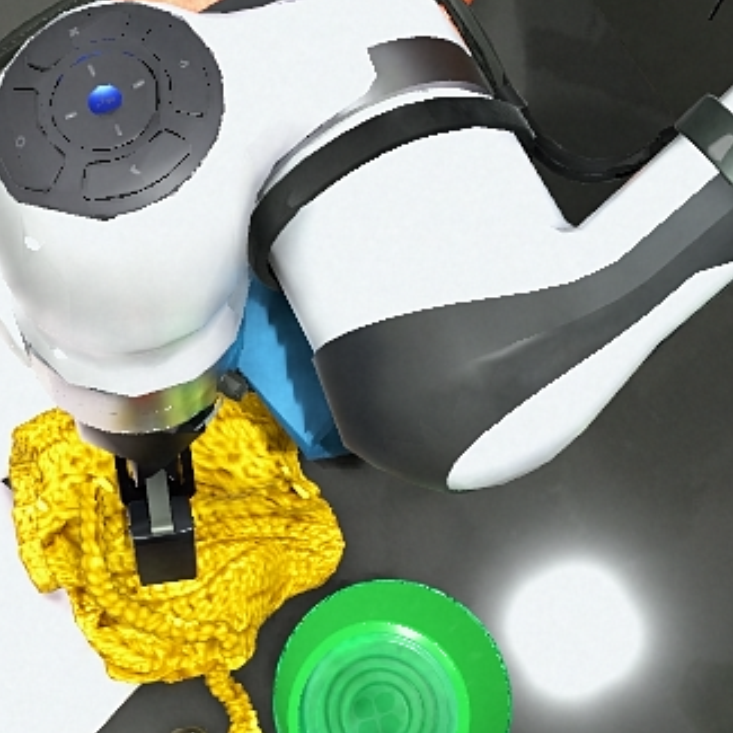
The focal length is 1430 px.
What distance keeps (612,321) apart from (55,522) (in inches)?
14.44

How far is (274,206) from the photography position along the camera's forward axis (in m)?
0.46

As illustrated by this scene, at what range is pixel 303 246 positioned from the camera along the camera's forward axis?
0.46 meters

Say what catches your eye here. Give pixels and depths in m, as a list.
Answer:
- green container [382,727]: 0.750 m

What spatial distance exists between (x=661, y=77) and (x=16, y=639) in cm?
150.9

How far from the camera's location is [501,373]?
1.399 feet

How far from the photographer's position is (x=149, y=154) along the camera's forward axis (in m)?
0.40

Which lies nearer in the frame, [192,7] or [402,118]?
[402,118]

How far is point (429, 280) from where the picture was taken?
1.425 feet

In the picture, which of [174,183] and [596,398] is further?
[596,398]

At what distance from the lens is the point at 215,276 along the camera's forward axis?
458mm

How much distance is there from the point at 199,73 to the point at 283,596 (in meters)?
0.40

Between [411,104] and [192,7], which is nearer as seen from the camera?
[411,104]

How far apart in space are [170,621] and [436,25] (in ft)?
1.18

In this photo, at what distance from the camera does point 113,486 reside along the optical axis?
2.346ft

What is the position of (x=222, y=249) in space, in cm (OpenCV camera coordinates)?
(-4.5, -3.7, 44.8)

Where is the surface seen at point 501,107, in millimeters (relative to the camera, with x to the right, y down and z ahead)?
(45, -86, 474)

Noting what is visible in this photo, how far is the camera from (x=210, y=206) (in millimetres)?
421
